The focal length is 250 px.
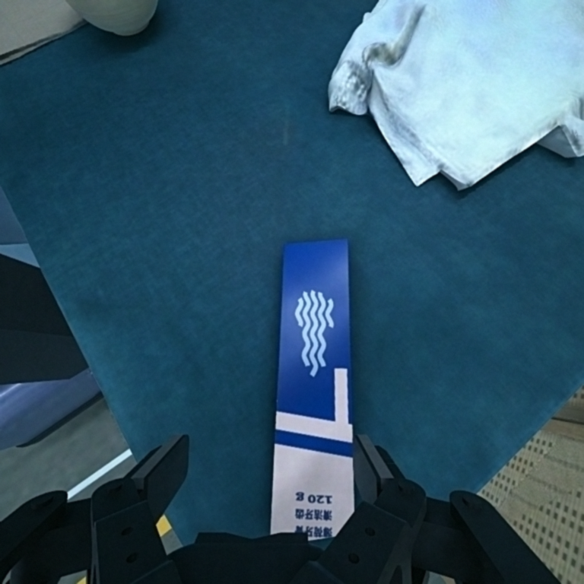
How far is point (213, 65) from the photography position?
0.291 metres

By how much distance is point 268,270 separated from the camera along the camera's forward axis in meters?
0.223

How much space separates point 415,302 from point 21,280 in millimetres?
547

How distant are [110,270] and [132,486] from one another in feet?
0.641

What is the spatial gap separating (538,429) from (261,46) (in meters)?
0.473

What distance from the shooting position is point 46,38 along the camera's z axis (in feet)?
0.994

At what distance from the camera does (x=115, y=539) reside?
2.38 inches

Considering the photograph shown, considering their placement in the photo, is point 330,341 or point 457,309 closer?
point 330,341

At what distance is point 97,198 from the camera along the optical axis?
0.244 m

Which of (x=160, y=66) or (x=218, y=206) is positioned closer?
(x=218, y=206)

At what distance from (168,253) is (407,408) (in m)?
0.242

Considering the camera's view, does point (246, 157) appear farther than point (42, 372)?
No

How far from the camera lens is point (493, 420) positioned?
18.9cm

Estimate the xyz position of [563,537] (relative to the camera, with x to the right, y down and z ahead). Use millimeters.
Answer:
(560, 506, 509)

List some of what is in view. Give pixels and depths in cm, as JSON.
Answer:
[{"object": "toothpaste box", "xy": [321, 455], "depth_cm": 16.7}]

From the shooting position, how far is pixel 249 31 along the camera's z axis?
307mm

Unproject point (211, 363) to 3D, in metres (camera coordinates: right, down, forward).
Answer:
(-0.065, 0.059, 0.201)

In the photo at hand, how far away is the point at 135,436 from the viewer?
0.615 feet
